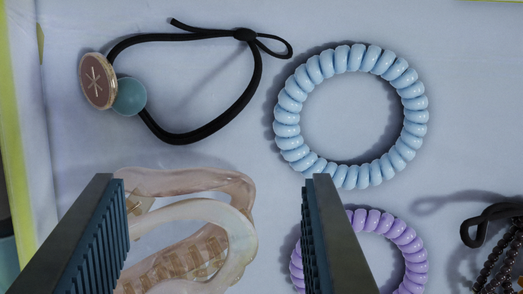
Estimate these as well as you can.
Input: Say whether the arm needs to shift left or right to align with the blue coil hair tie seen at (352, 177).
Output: Going by the photo, right.
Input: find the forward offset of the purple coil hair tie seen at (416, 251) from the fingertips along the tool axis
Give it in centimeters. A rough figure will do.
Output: 5 cm forward.
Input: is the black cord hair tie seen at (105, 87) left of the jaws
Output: yes
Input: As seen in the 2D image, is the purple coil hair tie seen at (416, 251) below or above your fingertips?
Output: The purple coil hair tie seen at (416, 251) appears below the fingertips in the 2D image.
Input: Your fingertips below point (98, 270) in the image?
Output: No.
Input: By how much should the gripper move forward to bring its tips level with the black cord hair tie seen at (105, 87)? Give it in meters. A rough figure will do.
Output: Roughly 0.05 m ahead of the tips.
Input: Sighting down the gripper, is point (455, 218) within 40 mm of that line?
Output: no
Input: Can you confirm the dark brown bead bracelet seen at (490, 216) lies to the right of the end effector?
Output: yes
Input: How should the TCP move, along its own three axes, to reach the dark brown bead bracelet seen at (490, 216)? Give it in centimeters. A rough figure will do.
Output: The gripper should go 10 cm right, 3 cm down and 5 cm forward.
